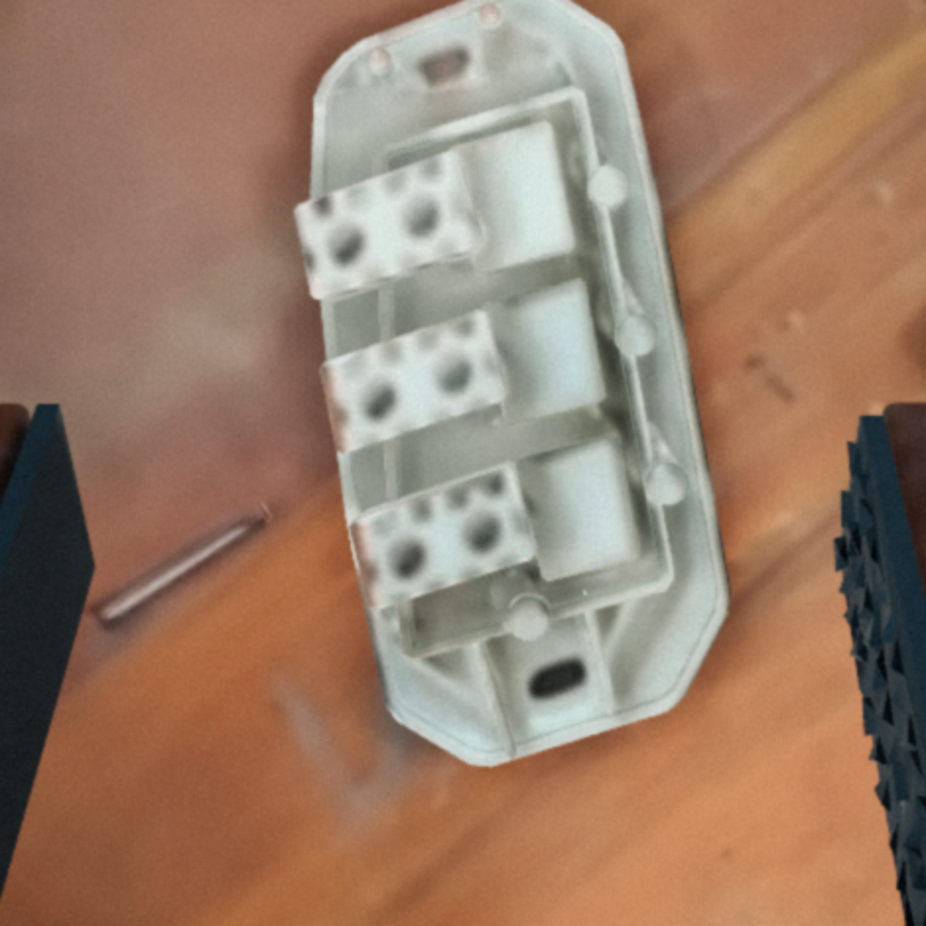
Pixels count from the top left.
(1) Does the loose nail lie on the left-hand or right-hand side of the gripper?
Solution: left
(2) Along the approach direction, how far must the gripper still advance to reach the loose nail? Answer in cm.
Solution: 6.2
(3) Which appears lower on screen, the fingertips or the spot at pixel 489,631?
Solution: the spot at pixel 489,631
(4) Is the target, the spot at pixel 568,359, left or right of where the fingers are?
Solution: right
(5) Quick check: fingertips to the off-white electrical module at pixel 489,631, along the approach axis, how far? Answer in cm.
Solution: 4.3
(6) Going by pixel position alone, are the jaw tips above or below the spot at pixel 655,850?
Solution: above
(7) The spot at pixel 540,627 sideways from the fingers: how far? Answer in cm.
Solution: right by 0.7
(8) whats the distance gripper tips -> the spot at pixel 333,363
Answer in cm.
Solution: 6.5
